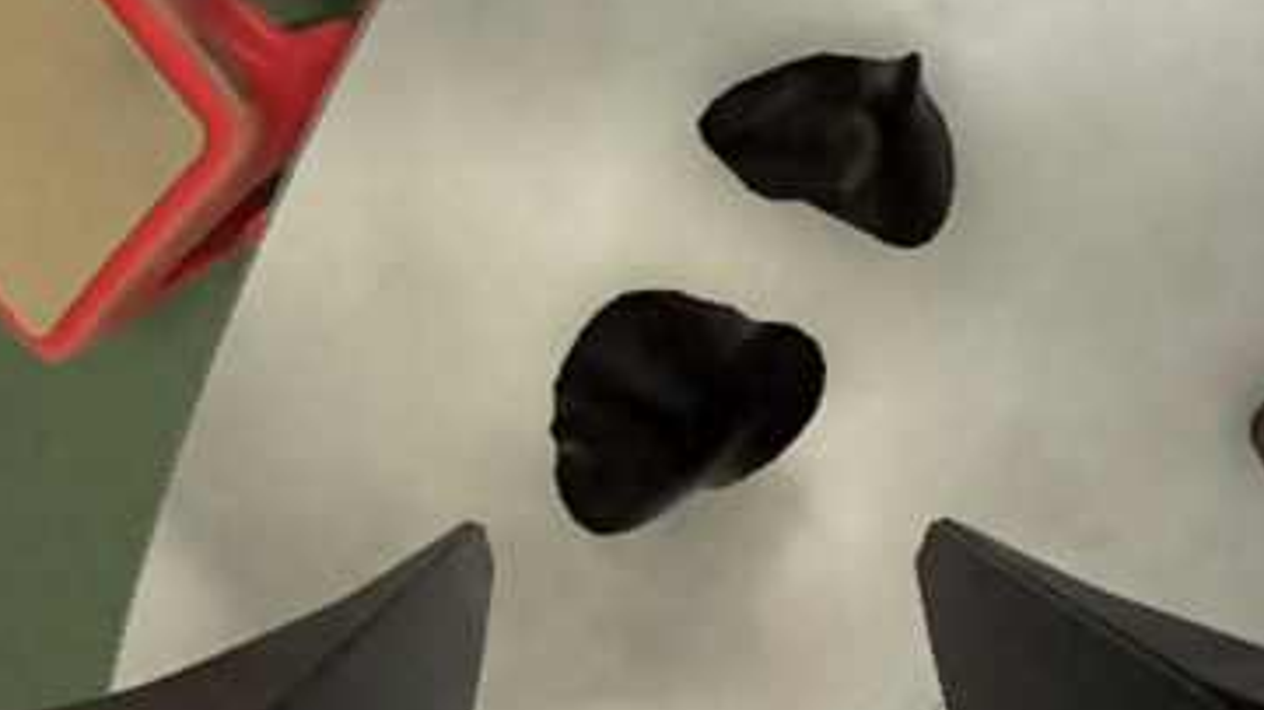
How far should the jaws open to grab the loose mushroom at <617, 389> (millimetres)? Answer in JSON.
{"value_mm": 45}
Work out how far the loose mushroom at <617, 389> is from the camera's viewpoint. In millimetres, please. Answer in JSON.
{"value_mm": 132}
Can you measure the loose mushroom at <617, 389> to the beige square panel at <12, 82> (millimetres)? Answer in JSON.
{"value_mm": 516}
